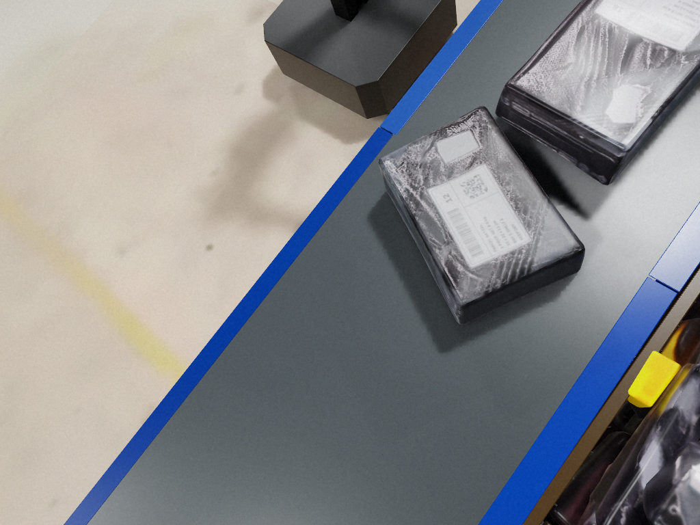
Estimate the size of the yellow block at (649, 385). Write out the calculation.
Real size ≈ 9.0 cm
Endpoints: (637, 406), (667, 358)
Size in the image = √((667 − 637)² + (406 − 358)²) = 57 px
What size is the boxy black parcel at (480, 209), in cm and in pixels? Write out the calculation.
Real size ≈ 30.8 cm
Endpoints: (437, 128), (526, 295)
Size in the image = √((526 − 437)² + (295 − 128)²) = 189 px
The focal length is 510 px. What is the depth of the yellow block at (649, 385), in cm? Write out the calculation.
Depth = focal length × real size / size in the image = 510 × 9.0 / 57 = 80.5 cm
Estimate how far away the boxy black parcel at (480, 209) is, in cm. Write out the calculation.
Depth = focal length × real size / size in the image = 510 × 30.8 / 189 = 83.1 cm
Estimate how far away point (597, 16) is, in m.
0.838
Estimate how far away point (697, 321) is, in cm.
82.5
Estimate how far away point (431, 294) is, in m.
0.886
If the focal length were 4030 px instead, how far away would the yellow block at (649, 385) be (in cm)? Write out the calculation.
Depth = focal length × real size / size in the image = 4030 × 9.0 / 57 = 636.3 cm
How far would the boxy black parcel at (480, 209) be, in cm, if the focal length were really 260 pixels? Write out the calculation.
Depth = focal length × real size / size in the image = 260 × 30.8 / 189 = 42.4 cm
